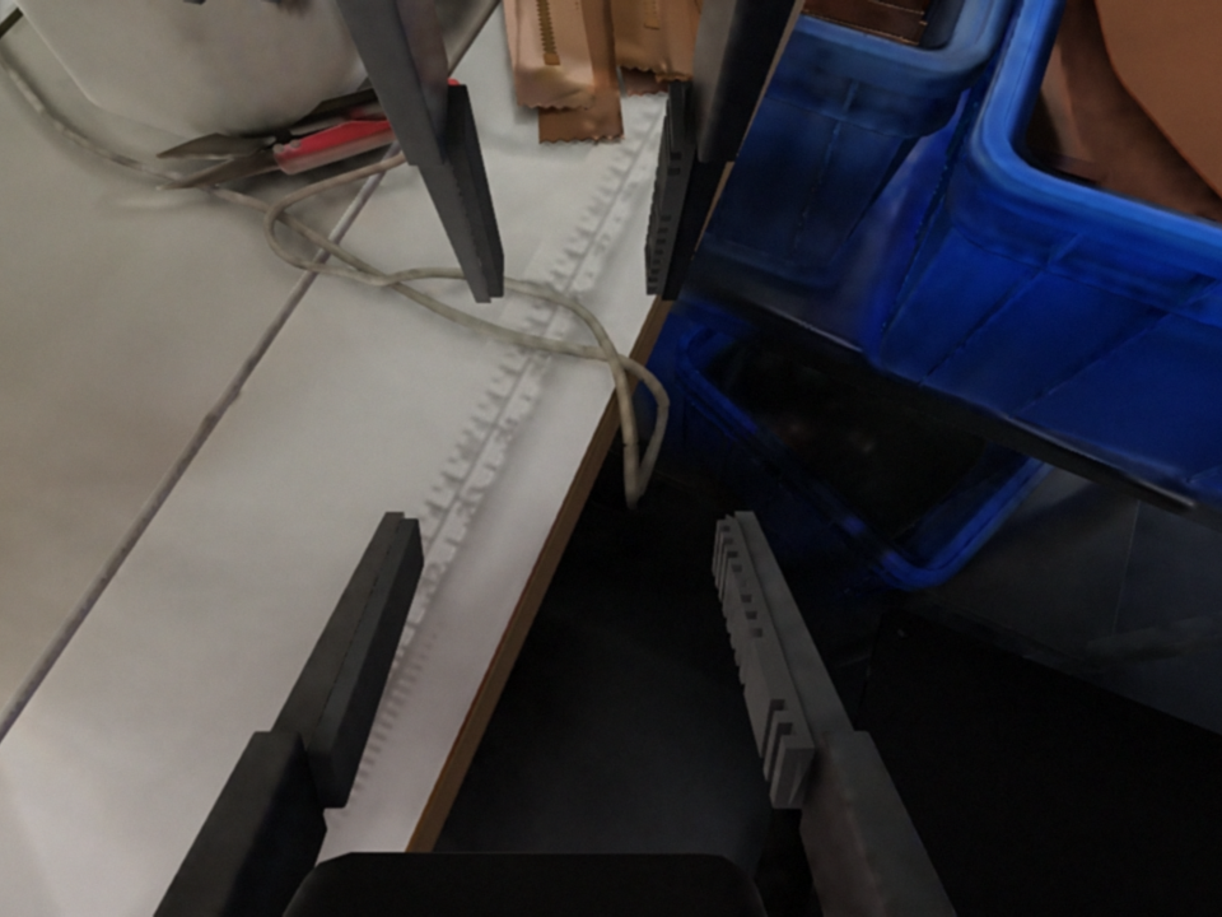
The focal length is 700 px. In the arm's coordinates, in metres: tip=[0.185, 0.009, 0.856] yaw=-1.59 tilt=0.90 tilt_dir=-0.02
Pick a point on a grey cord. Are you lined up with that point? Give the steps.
Grey cord: pixel (609, 352)
Spot straight below the gripper: (586, 720)
Gap right in the picture ~ 0.011 m
Gap up in the picture ~ 0.076 m
Picture right, in the arm's axes = (cos(yaw), sin(yaw)) = (cos(-1.59), sin(-1.59)) = (-0.019, -1.000)
Picture up, in the arm's axes = (-sin(yaw), cos(yaw)) = (1.000, -0.019)
Move = gap right * picture right + gap up * picture up = 0.011 * (-0.019, -1.000) + 0.076 * (1.000, -0.019) = (0.076, -0.012) m
Target = tip + move = (0.185, 0.009) + (0.076, -0.012) = (0.261, -0.003) m
Distance to move = sqrt(0.076**2 + (-0.012)**2) = 0.077 m
Lined up (within 0.02 m)? 0.077 >= 0.02, so no
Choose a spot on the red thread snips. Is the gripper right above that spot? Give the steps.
Red thread snips: pixel (340, 142)
Spot straight below the gripper: (586, 720)
Gap right in the picture ~ -0.083 m
Gap up in the picture ~ 0.161 m
Picture right, in the arm's axes = (cos(yaw), sin(yaw)) = (cos(-1.59), sin(-1.59)) = (-0.019, -1.000)
Picture up, in the arm's axes = (-sin(yaw), cos(yaw)) = (1.000, -0.019)
Move = gap right * picture right + gap up * picture up = -0.083 * (-0.019, -1.000) + 0.161 * (1.000, -0.019) = (0.163, 0.080) m
Target = tip + move = (0.185, 0.009) + (0.163, 0.080) = (0.348, 0.089) m
Distance to move = sqrt(0.163**2 + 0.080**2) = 0.182 m
Lined up (within 0.02 m)? 0.182 >= 0.02, so no
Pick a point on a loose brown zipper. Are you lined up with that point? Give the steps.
Loose brown zipper: pixel (545, 61)
Spot straight below the gripper: (586, 720)
Gap right in the picture ~ -0.011 m
Gap up in the picture ~ 0.204 m
Picture right, in the arm's axes = (cos(yaw), sin(yaw)) = (cos(-1.59), sin(-1.59)) = (-0.019, -1.000)
Picture up, in the arm's axes = (-sin(yaw), cos(yaw)) = (1.000, -0.019)
Move = gap right * picture right + gap up * picture up = -0.011 * (-0.019, -1.000) + 0.204 * (1.000, -0.019) = (0.204, 0.007) m
Target = tip + move = (0.185, 0.009) + (0.204, 0.007) = (0.389, 0.016) m
Distance to move = sqrt(0.204**2 + 0.007**2) = 0.204 m
Lined up (within 0.02 m)? 0.204 >= 0.02, so no
